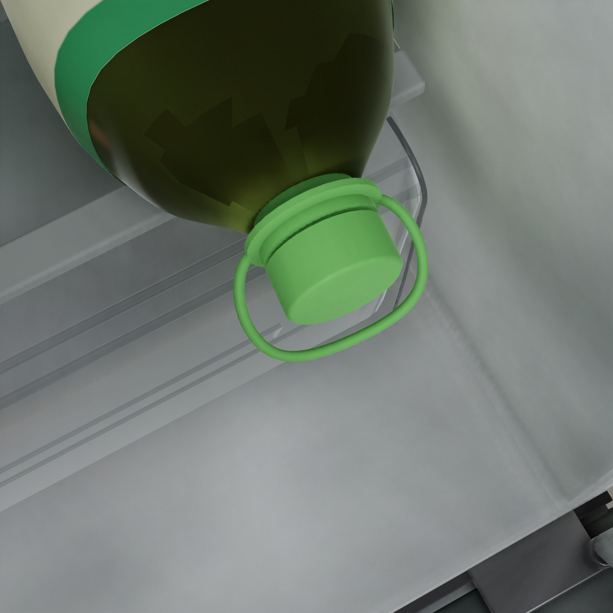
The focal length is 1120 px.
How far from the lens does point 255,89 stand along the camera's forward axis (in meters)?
0.267

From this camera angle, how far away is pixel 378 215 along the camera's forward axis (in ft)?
0.932

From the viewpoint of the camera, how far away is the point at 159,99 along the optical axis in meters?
0.267

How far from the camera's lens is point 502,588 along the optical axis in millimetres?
492

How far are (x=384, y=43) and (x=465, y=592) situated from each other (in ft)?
0.964

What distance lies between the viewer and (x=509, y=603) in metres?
0.490

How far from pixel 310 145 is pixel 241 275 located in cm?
3.9

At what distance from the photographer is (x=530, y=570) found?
494mm

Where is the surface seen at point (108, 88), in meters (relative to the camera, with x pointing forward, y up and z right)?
(0.270, 0.053, -0.048)

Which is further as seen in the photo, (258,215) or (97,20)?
(258,215)

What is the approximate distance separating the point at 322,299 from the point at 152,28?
77mm

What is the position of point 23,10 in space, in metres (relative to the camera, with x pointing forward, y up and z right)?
(0.279, 0.074, -0.071)

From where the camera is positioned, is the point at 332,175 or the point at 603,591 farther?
the point at 603,591

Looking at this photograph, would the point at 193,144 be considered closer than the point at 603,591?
Yes

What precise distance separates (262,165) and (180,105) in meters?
0.025

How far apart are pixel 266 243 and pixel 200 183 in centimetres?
2.2

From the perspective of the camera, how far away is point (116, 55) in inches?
10.45

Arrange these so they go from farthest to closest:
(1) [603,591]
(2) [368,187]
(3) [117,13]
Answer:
(1) [603,591], (2) [368,187], (3) [117,13]

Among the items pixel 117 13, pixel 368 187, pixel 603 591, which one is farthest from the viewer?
pixel 603 591

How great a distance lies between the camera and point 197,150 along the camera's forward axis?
0.274m

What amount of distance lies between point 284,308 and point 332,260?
0.020 m

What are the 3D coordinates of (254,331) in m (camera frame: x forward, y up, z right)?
(0.298, -0.007, -0.014)

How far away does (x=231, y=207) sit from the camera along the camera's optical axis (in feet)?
0.937
